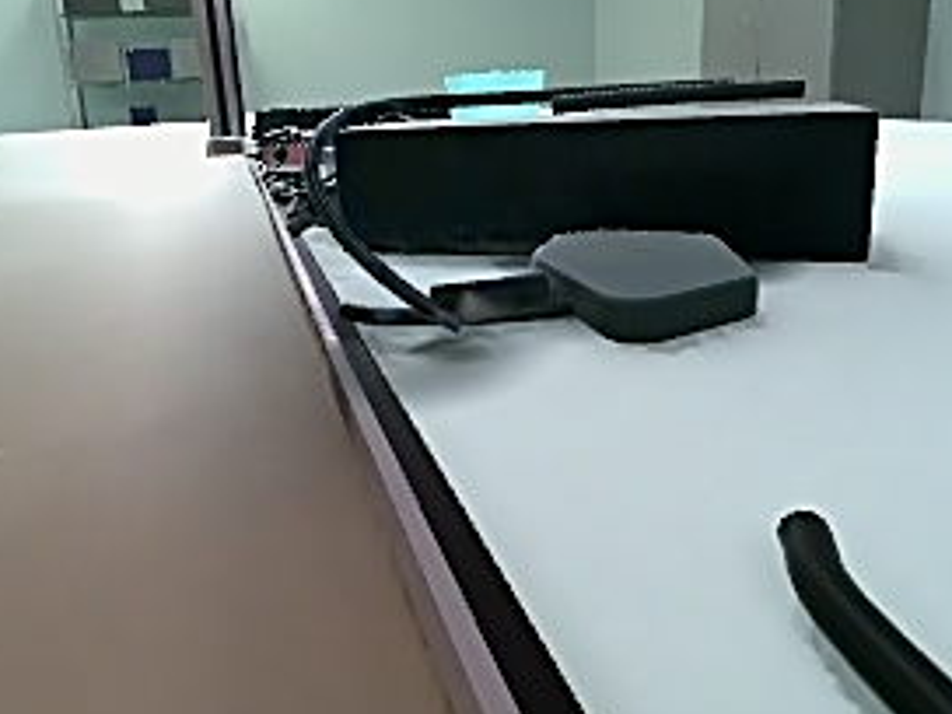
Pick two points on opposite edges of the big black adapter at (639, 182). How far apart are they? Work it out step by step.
Physical span ≈ 20.8 cm
Endpoints: (332, 182), (875, 182)
Apparent span = 875 − 332 = 543 px
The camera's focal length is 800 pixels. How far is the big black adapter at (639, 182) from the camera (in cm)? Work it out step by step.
Depth = focal length × physical span / apparent span = 800 × 20.8 / 543 = 30.6 cm
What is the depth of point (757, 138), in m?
0.286
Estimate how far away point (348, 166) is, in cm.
34.3
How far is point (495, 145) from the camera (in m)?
0.319
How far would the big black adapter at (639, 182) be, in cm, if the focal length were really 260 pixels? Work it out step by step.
Depth = focal length × physical span / apparent span = 260 × 20.8 / 543 = 10.0 cm
